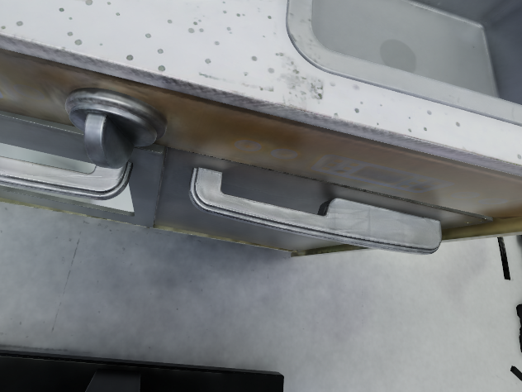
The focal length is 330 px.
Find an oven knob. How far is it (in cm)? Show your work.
Position in the image: (108, 129)
Edge pixels: (84, 146), (129, 112)
Span in the image = √((129 − 84)² + (146 − 112)²) = 56 px
Real span ≈ 3.0 cm
Depth = focal length × real span / span in the image = 330 × 3.0 / 56 = 17.7 cm
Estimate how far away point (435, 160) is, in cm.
20.1
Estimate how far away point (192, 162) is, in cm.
27.3
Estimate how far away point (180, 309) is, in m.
0.631
